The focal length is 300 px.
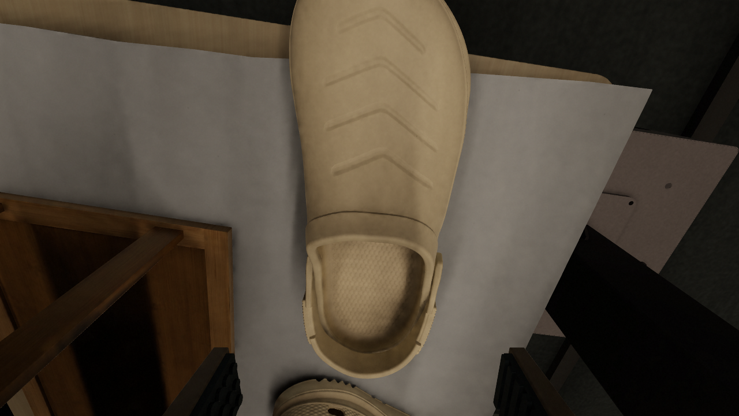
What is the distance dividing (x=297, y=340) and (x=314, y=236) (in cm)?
20.4

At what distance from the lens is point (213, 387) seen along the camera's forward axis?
0.076 metres

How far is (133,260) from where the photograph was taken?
201 millimetres

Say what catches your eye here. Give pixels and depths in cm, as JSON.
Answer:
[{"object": "beige clog", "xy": [357, 143], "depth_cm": 14.7}]

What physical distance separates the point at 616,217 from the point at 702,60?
1.798 ft

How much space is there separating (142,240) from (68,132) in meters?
0.096

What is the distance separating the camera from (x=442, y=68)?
0.481ft

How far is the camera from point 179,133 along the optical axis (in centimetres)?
21.9

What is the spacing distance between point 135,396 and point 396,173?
39.9cm

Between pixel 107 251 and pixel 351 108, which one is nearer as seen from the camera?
pixel 351 108

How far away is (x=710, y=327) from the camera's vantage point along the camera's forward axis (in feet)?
1.150

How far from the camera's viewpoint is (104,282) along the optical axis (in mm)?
180

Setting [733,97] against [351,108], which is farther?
[733,97]

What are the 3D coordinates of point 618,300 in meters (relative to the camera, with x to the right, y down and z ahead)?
(0.322, 0.120, 0.386)

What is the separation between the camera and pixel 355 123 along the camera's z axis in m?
0.146

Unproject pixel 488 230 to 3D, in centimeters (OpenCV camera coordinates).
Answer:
(9.9, 1.9, 24.8)

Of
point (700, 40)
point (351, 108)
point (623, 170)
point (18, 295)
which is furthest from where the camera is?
point (700, 40)

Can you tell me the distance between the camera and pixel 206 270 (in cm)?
25.7
